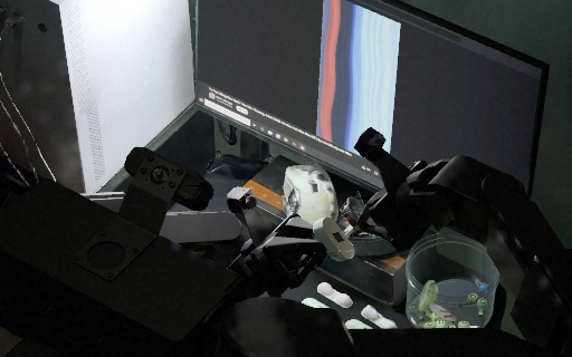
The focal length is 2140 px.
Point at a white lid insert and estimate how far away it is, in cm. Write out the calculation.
Position in the image: (327, 292)
Edges: (319, 285), (351, 305)
Size in the image = sqrt((351 - 319)^2 + (305 - 285)^2) = 38 px
True size ≈ 5.3 cm
Distance from the camera = focal length * true size / size in the image = 2140 * 5.3 / 38 = 298.5 cm
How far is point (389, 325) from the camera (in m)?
2.848
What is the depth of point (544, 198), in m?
3.093
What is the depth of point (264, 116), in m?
2.906
